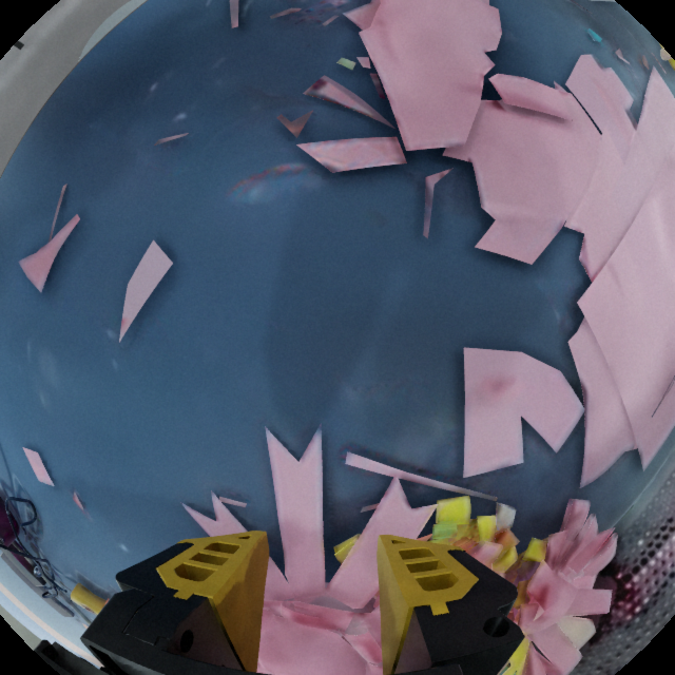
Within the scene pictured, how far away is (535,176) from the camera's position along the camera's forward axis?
105 mm

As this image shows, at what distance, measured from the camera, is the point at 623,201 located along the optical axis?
10.8 cm

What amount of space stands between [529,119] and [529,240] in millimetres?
65

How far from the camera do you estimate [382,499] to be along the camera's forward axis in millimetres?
132

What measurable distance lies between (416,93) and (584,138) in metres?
0.105

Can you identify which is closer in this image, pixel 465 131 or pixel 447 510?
pixel 465 131

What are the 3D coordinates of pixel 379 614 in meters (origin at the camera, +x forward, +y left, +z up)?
(0.111, -0.022, -0.147)

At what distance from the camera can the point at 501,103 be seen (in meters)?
0.097

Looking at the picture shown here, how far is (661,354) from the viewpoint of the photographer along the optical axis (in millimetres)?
127

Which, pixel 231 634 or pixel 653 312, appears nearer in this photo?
pixel 231 634

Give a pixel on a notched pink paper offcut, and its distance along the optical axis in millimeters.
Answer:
[494, 397], 126 millimeters

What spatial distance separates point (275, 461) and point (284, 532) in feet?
0.150

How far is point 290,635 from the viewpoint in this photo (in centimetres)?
10.8

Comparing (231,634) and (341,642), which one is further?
(341,642)

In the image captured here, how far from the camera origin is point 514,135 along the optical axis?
0.101 metres

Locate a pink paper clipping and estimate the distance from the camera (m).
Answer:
(439, 36), 0.085 m

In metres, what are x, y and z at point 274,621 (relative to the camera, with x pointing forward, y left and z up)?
(0.111, 0.035, -0.157)

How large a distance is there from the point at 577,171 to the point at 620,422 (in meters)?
0.165

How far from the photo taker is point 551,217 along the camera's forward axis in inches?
4.29
